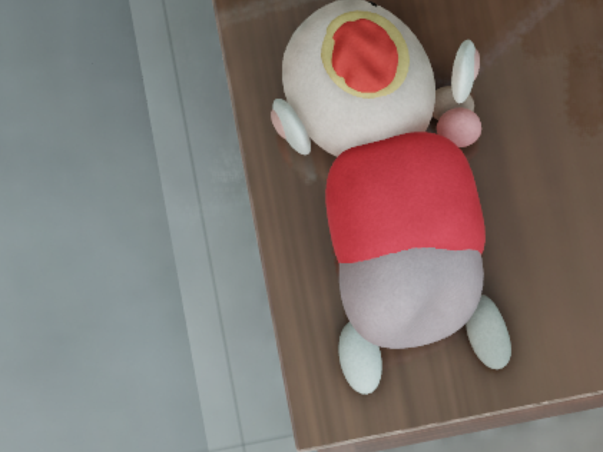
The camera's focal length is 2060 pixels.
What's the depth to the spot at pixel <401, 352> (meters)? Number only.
2.19

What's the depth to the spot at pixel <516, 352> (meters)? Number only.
2.19

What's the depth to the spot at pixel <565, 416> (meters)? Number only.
2.64

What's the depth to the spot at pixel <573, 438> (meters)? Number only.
2.63

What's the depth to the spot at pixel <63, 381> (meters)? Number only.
2.68

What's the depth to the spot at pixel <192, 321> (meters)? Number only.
2.69

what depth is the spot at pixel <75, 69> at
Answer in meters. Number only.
2.76

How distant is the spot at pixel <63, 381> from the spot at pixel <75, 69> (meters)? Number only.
0.42

